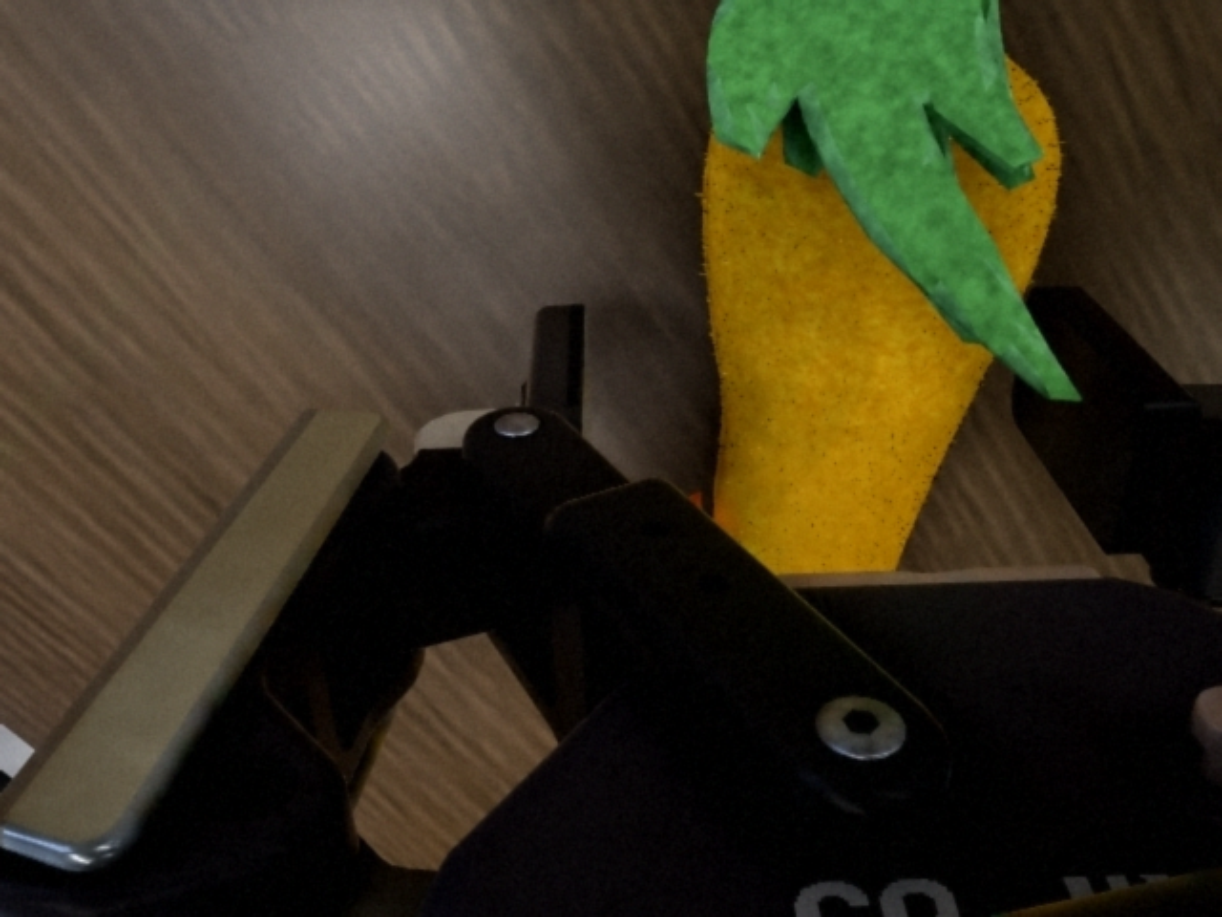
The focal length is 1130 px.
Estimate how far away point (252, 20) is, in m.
0.155
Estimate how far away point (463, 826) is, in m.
0.230
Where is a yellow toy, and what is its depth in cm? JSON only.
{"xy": [881, 191], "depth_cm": 10.2}
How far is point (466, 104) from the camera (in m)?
0.160
